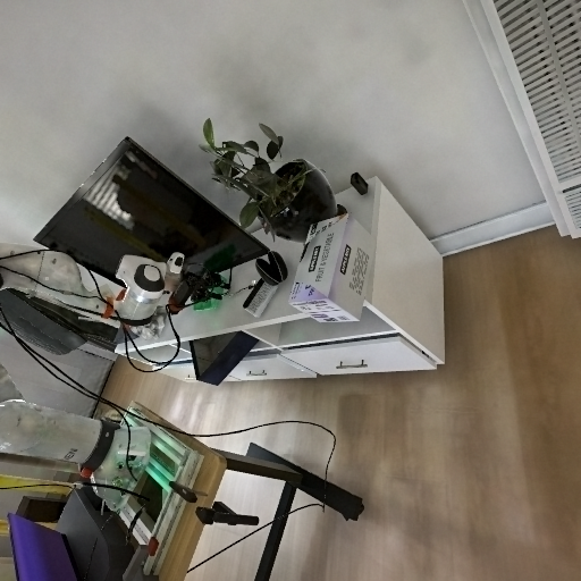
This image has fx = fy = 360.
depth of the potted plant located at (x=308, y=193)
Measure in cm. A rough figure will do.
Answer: Close to 99 centimeters.
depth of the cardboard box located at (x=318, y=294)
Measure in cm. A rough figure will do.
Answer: Close to 88 centimeters.
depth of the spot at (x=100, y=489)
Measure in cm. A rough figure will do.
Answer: Close to 96 centimeters.
